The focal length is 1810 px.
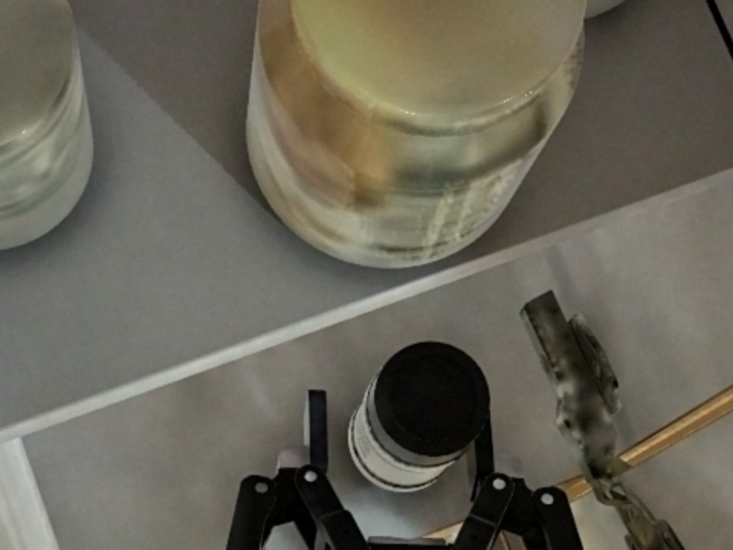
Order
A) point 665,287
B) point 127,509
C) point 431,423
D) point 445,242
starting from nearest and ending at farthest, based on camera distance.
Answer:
point 445,242, point 665,287, point 431,423, point 127,509

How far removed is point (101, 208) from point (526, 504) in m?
0.288

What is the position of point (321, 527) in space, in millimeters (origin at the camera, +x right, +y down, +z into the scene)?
(-17, 94, 671)

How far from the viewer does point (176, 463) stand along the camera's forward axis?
757 mm

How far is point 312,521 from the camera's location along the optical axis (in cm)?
70.0

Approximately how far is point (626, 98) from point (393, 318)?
0.314 m

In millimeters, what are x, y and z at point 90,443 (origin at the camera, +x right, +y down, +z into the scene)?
(-115, 70, 756)

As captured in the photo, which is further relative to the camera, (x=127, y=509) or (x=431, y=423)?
(x=127, y=509)

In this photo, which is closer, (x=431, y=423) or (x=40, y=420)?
(x=40, y=420)

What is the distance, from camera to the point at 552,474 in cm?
77.2

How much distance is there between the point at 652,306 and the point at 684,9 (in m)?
0.161

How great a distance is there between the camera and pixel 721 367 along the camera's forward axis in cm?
58.1

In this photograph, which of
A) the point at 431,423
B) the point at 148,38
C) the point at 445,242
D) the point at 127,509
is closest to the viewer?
the point at 445,242

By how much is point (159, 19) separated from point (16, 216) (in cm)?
7.6

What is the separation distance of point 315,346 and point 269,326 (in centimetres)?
32.0

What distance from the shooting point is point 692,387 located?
61.5cm

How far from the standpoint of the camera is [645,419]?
67.8 centimetres

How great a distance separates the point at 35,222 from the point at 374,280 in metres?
0.086

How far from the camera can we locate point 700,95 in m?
0.482

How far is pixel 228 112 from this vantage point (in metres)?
0.468

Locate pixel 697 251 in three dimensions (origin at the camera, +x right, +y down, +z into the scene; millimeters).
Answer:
(103, -7, 567)

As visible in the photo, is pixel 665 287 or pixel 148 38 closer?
pixel 148 38

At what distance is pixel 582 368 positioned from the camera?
711 mm
